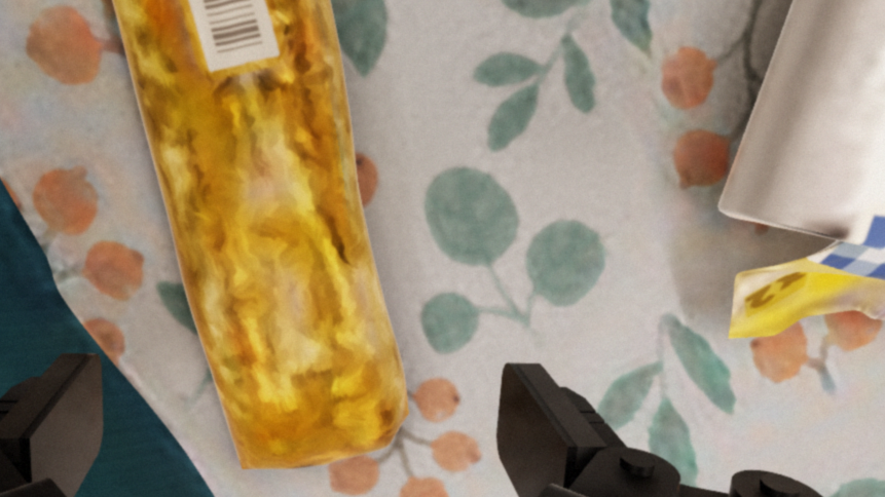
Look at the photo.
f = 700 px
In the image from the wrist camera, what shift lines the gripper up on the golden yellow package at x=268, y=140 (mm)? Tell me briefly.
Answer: The offset is 10mm to the left and 49mm up.
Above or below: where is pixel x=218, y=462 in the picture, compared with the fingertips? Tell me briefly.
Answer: In the picture, pixel x=218, y=462 is below the fingertips.
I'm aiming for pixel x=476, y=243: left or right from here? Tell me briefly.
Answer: My answer: right.
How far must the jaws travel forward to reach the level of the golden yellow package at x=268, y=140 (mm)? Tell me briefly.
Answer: 69mm more.
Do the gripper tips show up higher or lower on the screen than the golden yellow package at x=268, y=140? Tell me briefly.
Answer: In the photo, the gripper tips appear lower than the golden yellow package at x=268, y=140.
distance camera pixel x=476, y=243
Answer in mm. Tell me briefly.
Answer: It's roughly 249mm from the lens.
